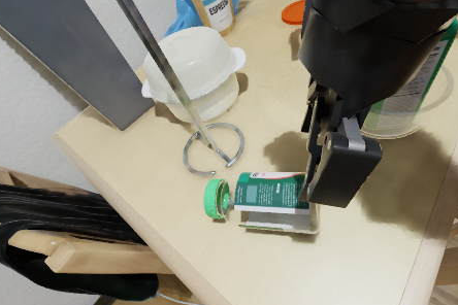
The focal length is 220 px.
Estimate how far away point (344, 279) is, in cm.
27.2
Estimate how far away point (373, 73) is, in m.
0.117
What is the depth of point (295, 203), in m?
0.264
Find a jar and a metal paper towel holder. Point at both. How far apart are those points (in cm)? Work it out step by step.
Jar: at (259, 206), depth ≈ 27.7 cm
Metal paper towel holder: at (133, 12), depth ≈ 24.0 cm
Offset in the image plane ≈ 26.0 cm
Depth offset = 27.7 − 24.0 = 3.7 cm
Total distance = √(offset in the image plane² + depth offset²) = √(26.0² + 3.7²) = 26.3 cm
